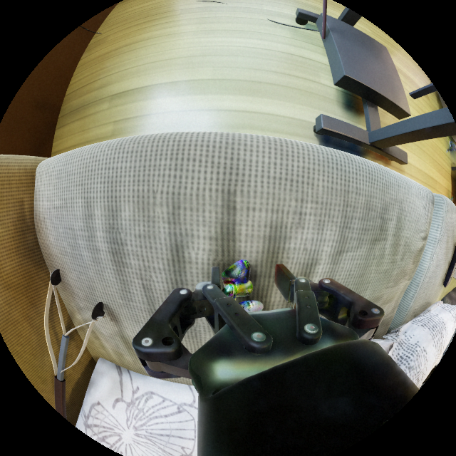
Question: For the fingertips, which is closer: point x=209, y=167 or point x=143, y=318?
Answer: point x=209, y=167

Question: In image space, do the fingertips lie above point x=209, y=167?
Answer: no

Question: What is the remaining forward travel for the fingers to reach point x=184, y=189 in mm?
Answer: 20

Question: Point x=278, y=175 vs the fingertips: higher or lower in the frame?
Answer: higher

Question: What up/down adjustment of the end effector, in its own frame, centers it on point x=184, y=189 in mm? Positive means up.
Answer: 81

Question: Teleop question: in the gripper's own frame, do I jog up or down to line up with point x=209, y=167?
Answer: up

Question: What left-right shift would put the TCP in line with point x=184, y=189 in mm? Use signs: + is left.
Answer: 62

